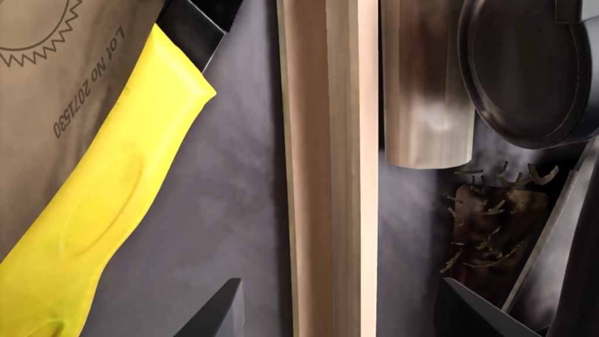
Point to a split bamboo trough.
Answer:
[323, 38]

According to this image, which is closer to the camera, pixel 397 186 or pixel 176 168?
pixel 176 168

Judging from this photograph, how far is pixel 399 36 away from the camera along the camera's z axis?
0.149 metres

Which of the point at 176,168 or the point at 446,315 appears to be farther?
the point at 176,168

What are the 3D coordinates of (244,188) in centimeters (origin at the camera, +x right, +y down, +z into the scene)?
(-2.1, 0.7, 17.3)

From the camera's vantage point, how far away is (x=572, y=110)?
10.6 centimetres

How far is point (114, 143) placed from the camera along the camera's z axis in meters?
0.138

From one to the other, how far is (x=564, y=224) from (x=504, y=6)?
0.392 ft

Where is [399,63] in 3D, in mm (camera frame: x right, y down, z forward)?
(33, -35, 151)

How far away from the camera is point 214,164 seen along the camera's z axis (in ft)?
0.552

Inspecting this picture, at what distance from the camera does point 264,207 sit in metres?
0.178

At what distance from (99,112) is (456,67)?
0.108 metres

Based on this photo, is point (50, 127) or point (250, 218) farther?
point (250, 218)

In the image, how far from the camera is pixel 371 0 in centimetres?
13.0

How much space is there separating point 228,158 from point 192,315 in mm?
66

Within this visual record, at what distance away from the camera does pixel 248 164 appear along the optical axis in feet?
0.562

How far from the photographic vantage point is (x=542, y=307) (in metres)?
0.207

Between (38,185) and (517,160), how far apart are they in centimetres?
18.3
